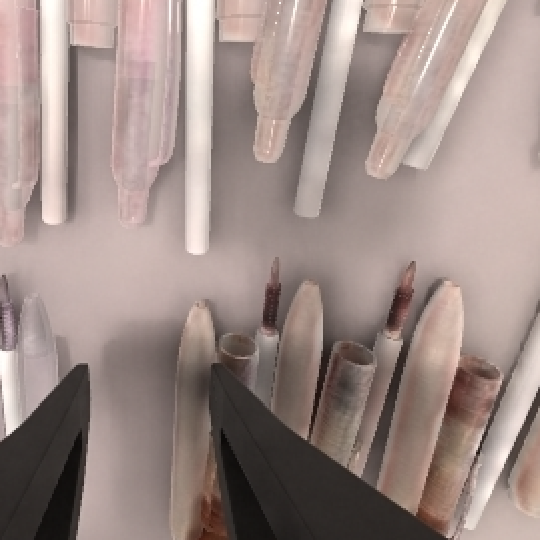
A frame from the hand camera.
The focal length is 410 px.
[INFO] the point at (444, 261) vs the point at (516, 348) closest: The point at (444, 261).
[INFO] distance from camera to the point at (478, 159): 11.8 cm.
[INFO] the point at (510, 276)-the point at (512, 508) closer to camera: The point at (510, 276).
